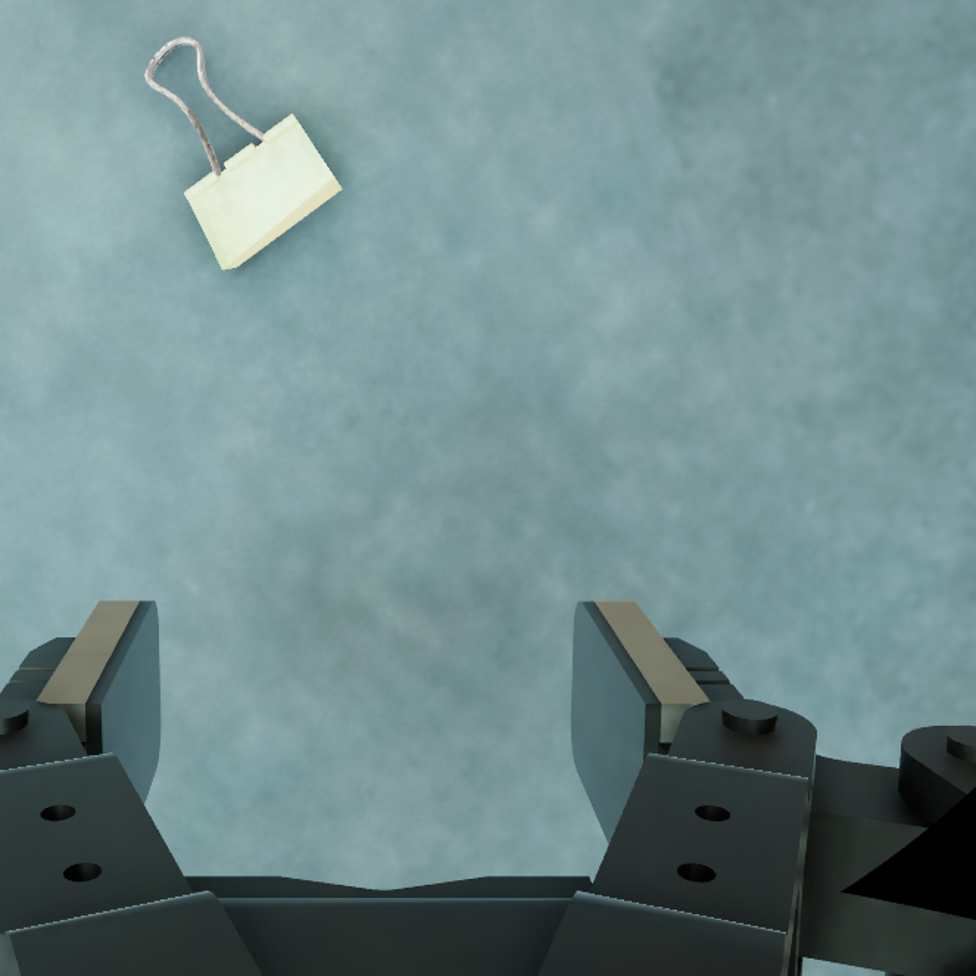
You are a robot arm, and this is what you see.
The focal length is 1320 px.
Work out how far the yellow binder clip near (242,199) is from the camera's viewpoint.
1. 0.95m
2. 0.46m
3. 0.66m
4. 0.32m
Answer:
4. 0.32m
How far must the arm move sideways so the gripper is aligned with the yellow binder clip near (242,199)?
1. 0.03m left
2. 0.03m right
Answer:
1. 0.03m left
In the robot's wrist image, does the tool tip move up or down to aim at the yellow binder clip near (242,199)?
1. down
2. up
Answer:
2. up
Side of the spot at (283,165) with respect to the end effector: left or right?
1. right
2. left
Answer:
2. left
In the wrist image, what vertical offset does the spot at (283,165) have from the end effector's pointing axis?
1. 0.07m up
2. 0.07m down
Answer:
1. 0.07m up
Would you say the spot at (810,639) is left or right of the gripper?
1. left
2. right
Answer:
2. right
Would a 0.34m advance of the TCP along its approach vector fall short of the spot at (810,639)?
1. No
2. Yes
Answer:
1. No
What advance is still needed to bring the fingertips level with the spot at (283,165)?
1. 0.17m
2. 0.65m
3. 0.33m
Answer:
1. 0.17m
